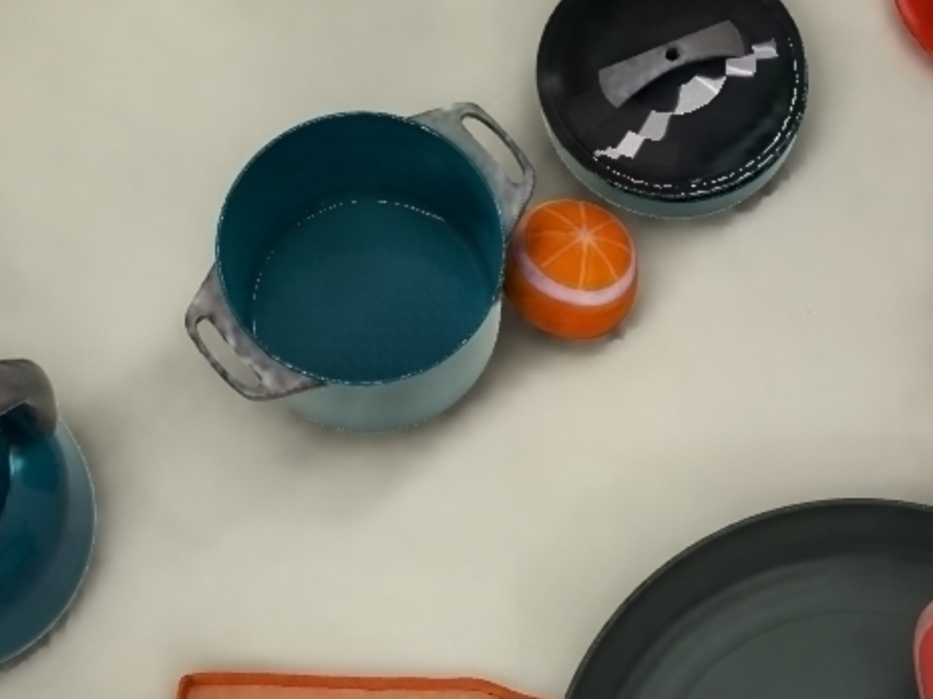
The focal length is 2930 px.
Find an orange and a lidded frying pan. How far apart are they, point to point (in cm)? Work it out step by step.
Orange: pixel (555, 254), depth ≈ 117.4 cm
Lidded frying pan: pixel (712, 59), depth ≈ 120.8 cm
Offset across the image ≈ 10.4 cm
Depth offset = 120.8 - 117.4 = 3.4 cm
Total distance = √(offset across the image² + depth offset²) = √(10.4² + 3.4²) = 10.9 cm
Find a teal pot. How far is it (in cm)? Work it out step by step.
Location: (370, 288)
Edges: (310, 419), (409, 116)
Size in the image = √((409 - 310)² + (419 - 116)²) = 319 px
Actual size ≈ 12.9 cm
Distance from the camera = focal length × actual size / size in the image = 2930 × 12.9 / 319 = 118.5 cm
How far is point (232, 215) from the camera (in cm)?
115.5
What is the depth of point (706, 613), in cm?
116.6
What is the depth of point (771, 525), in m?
1.154
